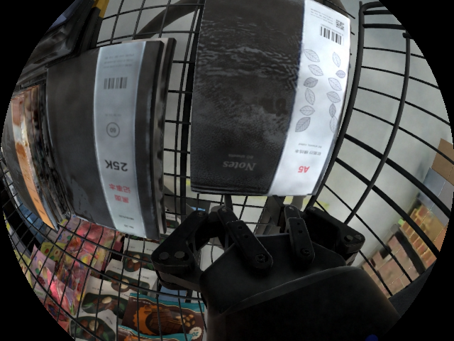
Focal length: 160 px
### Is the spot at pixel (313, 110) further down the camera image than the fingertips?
No

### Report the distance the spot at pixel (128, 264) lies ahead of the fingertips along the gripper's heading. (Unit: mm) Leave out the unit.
55

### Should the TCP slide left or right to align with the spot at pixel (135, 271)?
left

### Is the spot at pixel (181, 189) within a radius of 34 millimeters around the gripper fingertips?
No

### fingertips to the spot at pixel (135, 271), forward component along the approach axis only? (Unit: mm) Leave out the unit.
49

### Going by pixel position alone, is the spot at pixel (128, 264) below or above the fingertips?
Below

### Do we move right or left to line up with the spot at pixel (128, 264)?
left

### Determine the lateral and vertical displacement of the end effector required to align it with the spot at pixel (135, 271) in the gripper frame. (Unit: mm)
left by 233, then down by 221

